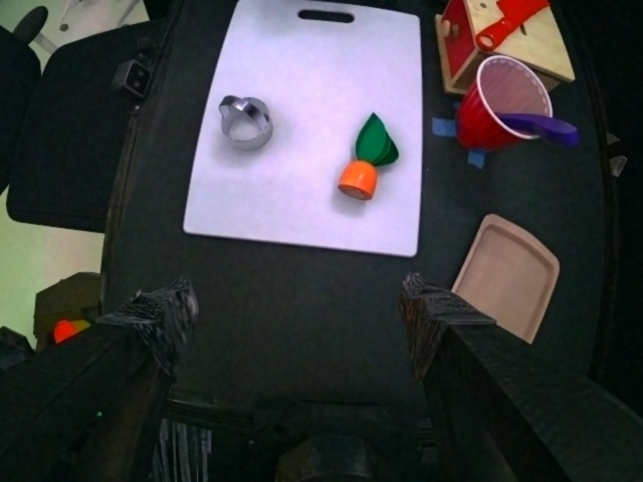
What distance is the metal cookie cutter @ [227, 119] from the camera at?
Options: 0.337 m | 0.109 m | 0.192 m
0.337 m

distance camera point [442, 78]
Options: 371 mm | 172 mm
371 mm

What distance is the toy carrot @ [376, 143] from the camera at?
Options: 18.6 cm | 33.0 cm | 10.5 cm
33.0 cm

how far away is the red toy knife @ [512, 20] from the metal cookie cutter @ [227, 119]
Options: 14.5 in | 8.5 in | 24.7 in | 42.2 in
14.5 in

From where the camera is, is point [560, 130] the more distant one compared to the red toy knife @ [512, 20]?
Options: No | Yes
No

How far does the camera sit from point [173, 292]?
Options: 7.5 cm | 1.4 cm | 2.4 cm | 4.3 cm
7.5 cm

